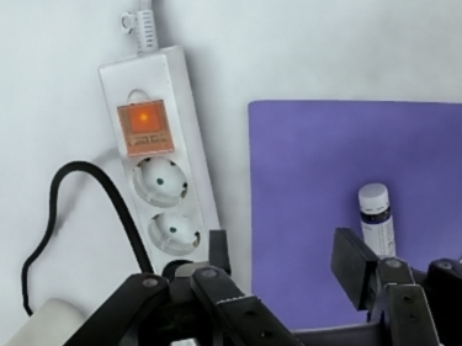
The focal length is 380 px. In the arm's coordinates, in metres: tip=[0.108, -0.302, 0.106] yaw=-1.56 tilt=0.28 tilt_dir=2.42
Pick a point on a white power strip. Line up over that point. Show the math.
White power strip: pixel (148, 78)
Going straight down, the gripper lands at: (282, 151)
Gap right in the picture ~ -0.084 m
Gap up in the picture ~ 0.056 m
Picture right, in the arm's axes = (cos(yaw), sin(yaw)) = (cos(-1.56), sin(-1.56)) = (0.011, -1.000)
Picture up, in the arm's axes = (-sin(yaw), cos(yaw)) = (1.000, 0.011)
Move = gap right * picture right + gap up * picture up = -0.084 * (0.011, -1.000) + 0.056 * (1.000, 0.011) = (0.055, 0.085) m
Target = tip + move = (0.108, -0.302) + (0.055, 0.085) = (0.163, -0.217) m
Distance to move = sqrt(0.055**2 + 0.085**2) = 0.101 m
Lined up before the move (within 0.02 m)? 0.101 >= 0.02, so no
